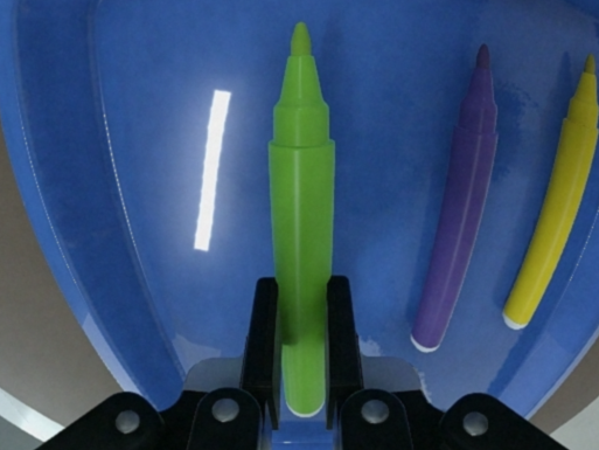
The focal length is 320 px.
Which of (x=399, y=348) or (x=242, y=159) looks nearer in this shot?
(x=242, y=159)

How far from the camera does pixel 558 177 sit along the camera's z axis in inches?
3.65

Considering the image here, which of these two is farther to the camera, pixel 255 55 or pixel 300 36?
pixel 255 55

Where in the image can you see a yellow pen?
(543,248)

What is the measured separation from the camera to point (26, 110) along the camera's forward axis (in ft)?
0.223

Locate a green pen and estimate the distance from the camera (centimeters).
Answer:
[295,111], 6.3 centimeters

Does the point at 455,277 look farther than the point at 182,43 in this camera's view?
Yes

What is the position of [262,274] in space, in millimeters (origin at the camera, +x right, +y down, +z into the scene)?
(-15, 20, 127)

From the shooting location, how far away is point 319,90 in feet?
0.214

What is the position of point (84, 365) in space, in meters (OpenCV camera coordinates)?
(-0.158, 0.104, 0.184)

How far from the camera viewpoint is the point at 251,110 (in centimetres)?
9.5

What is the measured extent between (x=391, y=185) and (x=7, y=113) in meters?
0.131

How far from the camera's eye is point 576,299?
0.125m

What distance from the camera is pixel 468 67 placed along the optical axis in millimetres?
85

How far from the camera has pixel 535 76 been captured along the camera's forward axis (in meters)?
0.083

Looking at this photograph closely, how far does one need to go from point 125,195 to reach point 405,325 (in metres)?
0.134

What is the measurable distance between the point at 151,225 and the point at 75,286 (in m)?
0.040

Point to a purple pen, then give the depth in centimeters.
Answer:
(476, 108), 8.0 centimeters

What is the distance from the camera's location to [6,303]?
0.536 feet

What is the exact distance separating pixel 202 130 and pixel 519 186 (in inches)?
4.69
